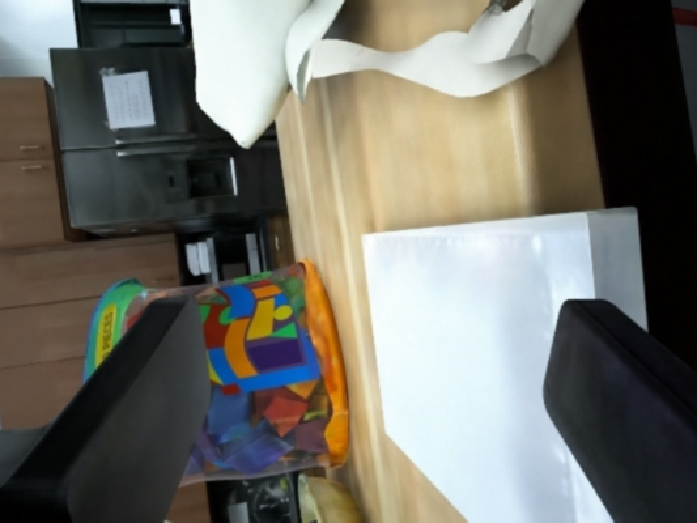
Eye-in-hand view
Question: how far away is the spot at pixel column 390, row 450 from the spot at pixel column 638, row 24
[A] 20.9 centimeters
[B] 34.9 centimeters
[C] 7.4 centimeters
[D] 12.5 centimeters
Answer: B

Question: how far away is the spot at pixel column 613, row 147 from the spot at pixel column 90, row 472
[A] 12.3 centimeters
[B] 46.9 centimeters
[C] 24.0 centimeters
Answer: C

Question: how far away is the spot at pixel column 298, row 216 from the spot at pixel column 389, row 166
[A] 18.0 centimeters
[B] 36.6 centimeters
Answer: B

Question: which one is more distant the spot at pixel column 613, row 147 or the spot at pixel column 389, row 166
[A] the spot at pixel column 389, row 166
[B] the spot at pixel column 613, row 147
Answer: A

